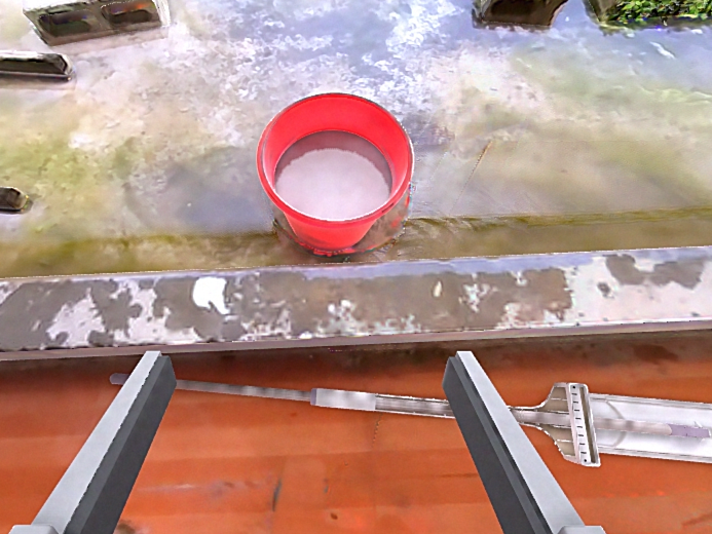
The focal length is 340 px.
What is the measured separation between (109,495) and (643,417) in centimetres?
102.4

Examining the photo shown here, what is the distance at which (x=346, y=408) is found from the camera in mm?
739

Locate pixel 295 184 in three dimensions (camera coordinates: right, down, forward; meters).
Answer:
(-0.143, -0.184, 0.728)

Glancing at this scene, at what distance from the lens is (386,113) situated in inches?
27.62

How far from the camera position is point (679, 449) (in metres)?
0.810

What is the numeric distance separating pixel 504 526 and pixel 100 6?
1.459 meters

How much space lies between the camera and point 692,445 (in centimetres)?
81.5

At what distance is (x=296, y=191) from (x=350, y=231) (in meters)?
0.149

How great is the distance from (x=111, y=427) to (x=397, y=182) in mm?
695

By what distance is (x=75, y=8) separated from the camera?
2.945 ft

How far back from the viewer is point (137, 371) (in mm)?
86

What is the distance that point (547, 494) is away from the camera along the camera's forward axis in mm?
74

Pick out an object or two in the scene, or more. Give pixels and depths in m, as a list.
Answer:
- hollow concrete block [61,9]: 0.886 m
- red bucket [320,177]: 0.740 m

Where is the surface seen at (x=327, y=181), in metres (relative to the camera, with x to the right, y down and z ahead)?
(-0.074, -0.191, 0.739)

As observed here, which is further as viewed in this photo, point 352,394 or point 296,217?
point 352,394

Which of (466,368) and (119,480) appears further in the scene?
(466,368)

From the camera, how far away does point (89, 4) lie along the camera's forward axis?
90.3 centimetres

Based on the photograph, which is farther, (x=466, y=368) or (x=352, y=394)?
(x=352, y=394)
